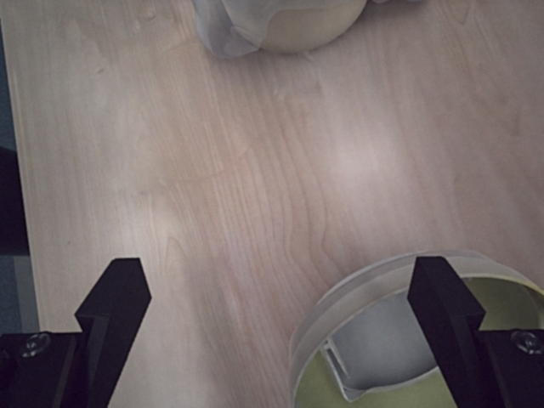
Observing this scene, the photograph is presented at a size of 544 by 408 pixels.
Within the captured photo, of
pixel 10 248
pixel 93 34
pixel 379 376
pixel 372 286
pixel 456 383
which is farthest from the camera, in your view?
pixel 10 248

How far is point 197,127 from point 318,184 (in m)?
0.118

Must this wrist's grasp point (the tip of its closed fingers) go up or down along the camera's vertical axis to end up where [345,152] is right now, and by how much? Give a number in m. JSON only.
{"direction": "up", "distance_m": 0.061}

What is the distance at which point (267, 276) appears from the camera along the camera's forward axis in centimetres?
25.9

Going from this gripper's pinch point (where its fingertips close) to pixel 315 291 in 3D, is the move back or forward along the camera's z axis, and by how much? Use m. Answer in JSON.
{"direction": "forward", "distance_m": 0.161}

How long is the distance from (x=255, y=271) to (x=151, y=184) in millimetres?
120

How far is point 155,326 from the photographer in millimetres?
269

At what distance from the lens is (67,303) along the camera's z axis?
0.944 ft

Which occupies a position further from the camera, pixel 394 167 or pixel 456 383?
pixel 394 167

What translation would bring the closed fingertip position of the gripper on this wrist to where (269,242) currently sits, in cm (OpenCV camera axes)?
(-0.3, 1.0, 17.4)

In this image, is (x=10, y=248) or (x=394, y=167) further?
(x=10, y=248)

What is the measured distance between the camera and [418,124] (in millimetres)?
257

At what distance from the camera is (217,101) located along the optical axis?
0.964ft

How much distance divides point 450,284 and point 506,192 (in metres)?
0.205

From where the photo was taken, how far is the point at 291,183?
10.56 inches

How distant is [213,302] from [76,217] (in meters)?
0.151

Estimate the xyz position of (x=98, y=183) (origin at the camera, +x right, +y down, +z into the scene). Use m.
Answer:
(-0.158, -0.019, 0.303)

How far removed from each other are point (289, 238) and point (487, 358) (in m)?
0.200

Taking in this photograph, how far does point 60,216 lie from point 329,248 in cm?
24.3

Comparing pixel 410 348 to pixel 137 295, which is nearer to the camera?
pixel 137 295

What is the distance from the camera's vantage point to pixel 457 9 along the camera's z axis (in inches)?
10.50

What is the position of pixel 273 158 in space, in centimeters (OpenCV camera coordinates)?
(0.1, -3.8, 27.5)

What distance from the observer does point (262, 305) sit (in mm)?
256

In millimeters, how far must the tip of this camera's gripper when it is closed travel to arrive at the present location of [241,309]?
182

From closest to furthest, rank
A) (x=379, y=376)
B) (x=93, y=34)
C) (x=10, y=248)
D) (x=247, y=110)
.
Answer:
(x=379, y=376) < (x=247, y=110) < (x=93, y=34) < (x=10, y=248)

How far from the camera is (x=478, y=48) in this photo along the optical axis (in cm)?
25.8

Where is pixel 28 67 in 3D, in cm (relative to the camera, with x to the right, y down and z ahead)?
(-25.0, -14.0, 34.2)
